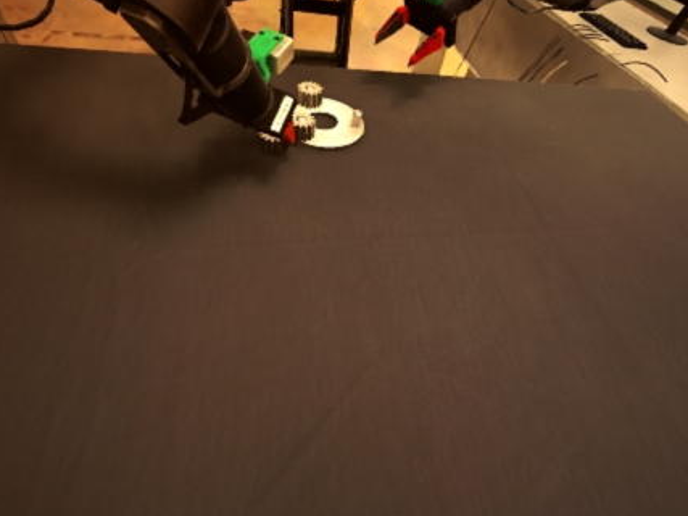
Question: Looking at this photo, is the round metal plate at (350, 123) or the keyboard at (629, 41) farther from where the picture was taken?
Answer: the keyboard

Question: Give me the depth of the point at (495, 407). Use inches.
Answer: 12.8 inches

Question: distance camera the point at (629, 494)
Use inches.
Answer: 11.6 inches

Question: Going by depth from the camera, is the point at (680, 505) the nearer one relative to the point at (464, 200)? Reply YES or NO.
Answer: YES

